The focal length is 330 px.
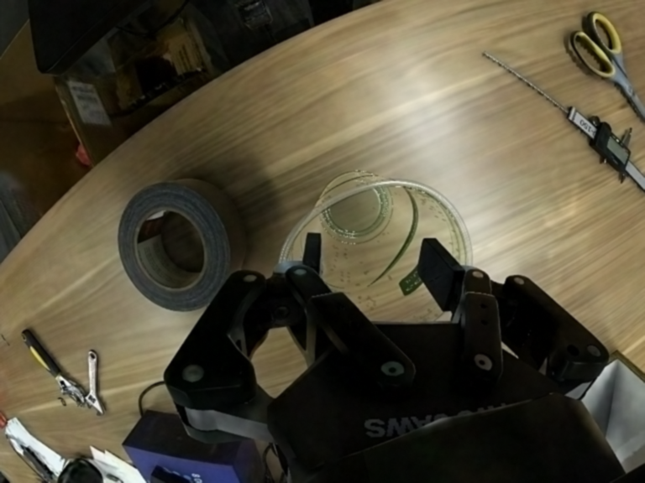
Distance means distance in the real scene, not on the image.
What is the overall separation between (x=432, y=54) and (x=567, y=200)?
0.216 m

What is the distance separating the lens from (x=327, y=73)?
282mm

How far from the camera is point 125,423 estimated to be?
16.60 inches

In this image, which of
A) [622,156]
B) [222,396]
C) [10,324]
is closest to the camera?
[222,396]

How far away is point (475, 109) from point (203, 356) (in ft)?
1.031

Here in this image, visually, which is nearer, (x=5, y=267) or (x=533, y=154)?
(x=533, y=154)

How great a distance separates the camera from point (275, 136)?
0.300 metres

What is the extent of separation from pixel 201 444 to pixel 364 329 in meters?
0.385

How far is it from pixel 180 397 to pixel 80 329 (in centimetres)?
46.0

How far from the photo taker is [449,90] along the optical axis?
27.6cm

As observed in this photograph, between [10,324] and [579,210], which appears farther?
[10,324]

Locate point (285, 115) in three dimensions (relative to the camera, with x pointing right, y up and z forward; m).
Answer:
(-0.036, 0.121, 0.294)

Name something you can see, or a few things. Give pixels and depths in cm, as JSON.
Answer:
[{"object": "adjustable wrench", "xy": [93, 388], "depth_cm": 40.0}, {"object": "digital calipers", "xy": [600, 145], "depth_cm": 25.7}, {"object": "scissors", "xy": [620, 78], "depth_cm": 23.5}, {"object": "black tape roll", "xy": [194, 293], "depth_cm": 29.2}]

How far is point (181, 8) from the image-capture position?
0.445m

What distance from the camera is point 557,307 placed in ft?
0.334

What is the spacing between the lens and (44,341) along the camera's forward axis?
1.310ft

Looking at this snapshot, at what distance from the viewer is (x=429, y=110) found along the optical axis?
28.3 centimetres

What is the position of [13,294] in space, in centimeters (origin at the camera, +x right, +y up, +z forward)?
(-54.2, -9.4, 38.5)
